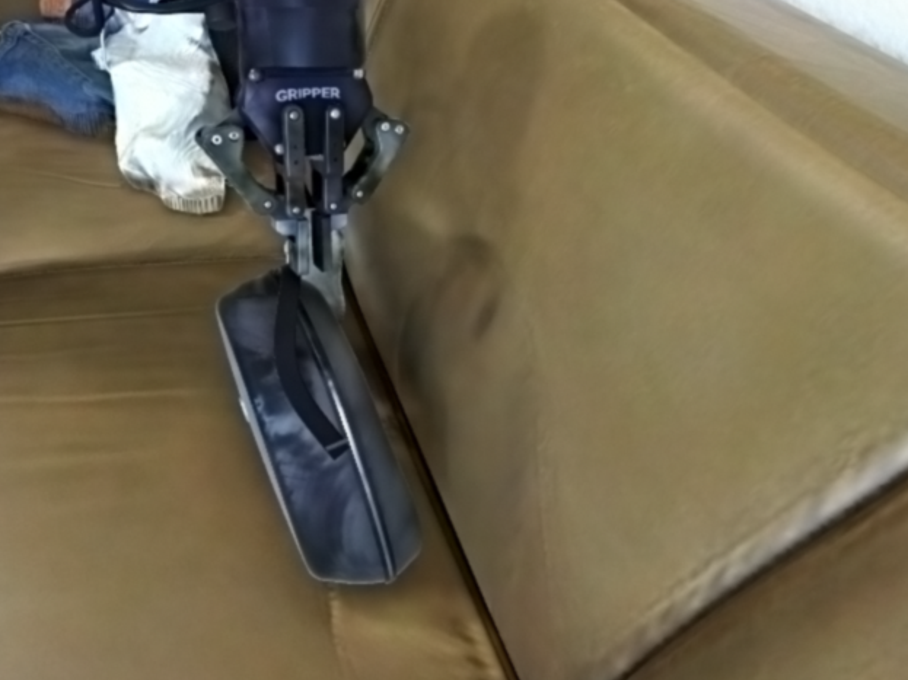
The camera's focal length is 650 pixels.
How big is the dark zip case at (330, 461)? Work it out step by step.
True span ~ 24.3 cm
Edges: (256, 276), (379, 582)
Apparent span = sqrt((379 - 256)**2 + (582 - 276)**2) = 330 px
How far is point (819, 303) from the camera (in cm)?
29.4
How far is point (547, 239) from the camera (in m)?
0.42
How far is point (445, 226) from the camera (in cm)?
51.5
